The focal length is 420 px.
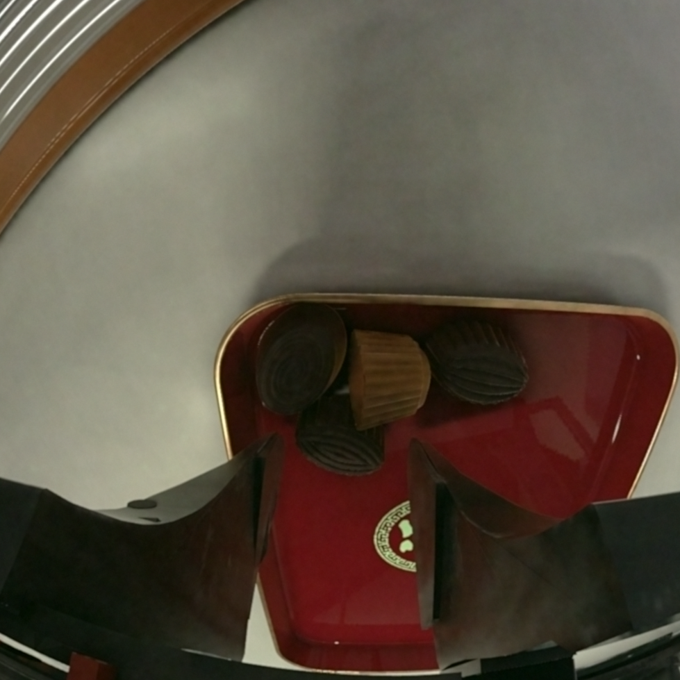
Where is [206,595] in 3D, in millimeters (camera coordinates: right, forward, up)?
(-29, 74, -53)

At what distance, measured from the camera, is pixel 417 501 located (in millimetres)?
120

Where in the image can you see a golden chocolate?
(393,392)

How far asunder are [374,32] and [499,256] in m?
0.09

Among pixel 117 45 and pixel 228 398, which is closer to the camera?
pixel 117 45

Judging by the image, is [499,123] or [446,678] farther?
[499,123]

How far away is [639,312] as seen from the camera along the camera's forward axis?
11.2cm

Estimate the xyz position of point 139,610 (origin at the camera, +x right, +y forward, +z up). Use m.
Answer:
(-0.030, 0.047, -0.039)

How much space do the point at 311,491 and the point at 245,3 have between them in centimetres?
18.7

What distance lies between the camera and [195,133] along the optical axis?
0.12 metres

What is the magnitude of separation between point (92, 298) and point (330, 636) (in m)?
0.23

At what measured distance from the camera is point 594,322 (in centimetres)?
13.5

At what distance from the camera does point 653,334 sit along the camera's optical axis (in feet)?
0.41

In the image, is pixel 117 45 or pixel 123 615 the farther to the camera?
pixel 117 45

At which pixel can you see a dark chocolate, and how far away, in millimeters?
[483, 371], 126 millimeters

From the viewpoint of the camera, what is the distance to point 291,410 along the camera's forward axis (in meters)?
0.14

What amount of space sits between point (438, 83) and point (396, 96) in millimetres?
14

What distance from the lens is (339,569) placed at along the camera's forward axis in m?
0.19

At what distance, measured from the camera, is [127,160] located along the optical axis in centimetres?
12.5
